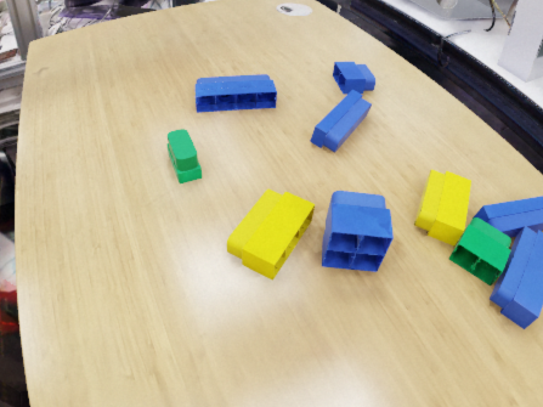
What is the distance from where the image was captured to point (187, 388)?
32.8 cm

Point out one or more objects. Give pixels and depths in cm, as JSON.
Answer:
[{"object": "long blue block", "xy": [349, 107], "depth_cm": 57.5}, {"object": "yellow block", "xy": [260, 250], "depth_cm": 39.7}, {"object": "green block", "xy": [486, 248], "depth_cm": 41.0}]

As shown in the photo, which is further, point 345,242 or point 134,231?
point 134,231

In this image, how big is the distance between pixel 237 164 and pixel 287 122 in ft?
0.398

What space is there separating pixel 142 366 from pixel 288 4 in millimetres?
916

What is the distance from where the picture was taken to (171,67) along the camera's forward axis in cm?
69.4

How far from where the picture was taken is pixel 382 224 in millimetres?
387

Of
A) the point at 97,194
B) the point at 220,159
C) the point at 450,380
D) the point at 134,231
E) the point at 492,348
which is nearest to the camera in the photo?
the point at 450,380

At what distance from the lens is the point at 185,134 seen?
50.1 cm

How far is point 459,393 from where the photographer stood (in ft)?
1.085

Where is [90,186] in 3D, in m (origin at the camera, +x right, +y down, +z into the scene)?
(-0.238, -0.020, 0.483)

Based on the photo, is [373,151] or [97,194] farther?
[373,151]

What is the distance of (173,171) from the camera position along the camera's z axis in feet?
1.672

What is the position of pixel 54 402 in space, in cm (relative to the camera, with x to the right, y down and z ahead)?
(-19.8, 19.1, 29.9)

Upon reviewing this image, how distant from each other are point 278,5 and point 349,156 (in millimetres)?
587

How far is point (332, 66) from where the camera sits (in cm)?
72.2

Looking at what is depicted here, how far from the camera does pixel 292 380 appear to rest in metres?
0.340

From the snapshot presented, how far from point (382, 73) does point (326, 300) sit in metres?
0.498
